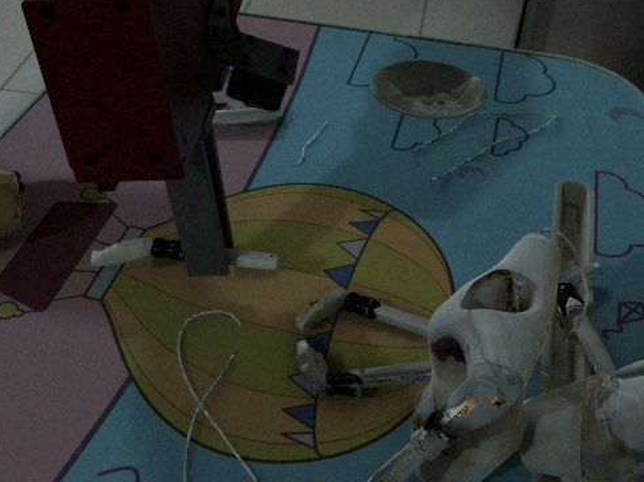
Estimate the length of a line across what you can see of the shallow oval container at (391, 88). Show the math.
Real size ≈ 8.0 cm
Edge pixels: (369, 82), (487, 95)
Apparent size = √((487 − 369)² + (95 − 82)²) = 119 px
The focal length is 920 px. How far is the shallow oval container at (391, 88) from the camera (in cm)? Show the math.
Distance from the camera = focal length × real size ÷ apparent size = 920 × 8.0 ÷ 119 = 61.8 cm
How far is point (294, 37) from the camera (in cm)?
70.2
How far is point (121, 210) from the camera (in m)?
0.537
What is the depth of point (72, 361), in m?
0.445
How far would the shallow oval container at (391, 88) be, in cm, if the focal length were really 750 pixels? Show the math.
Distance from the camera = focal length × real size ÷ apparent size = 750 × 8.0 ÷ 119 = 50.4 cm
